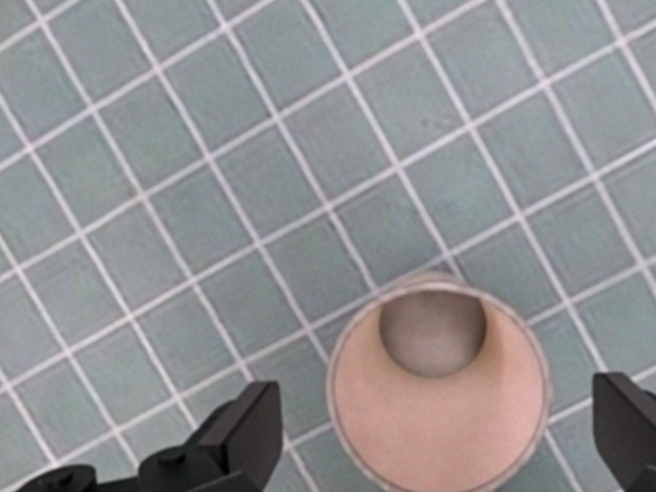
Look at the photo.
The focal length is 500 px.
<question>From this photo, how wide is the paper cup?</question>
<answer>About 7.1 centimeters.</answer>
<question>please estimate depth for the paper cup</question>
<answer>About 23.5 centimeters.</answer>
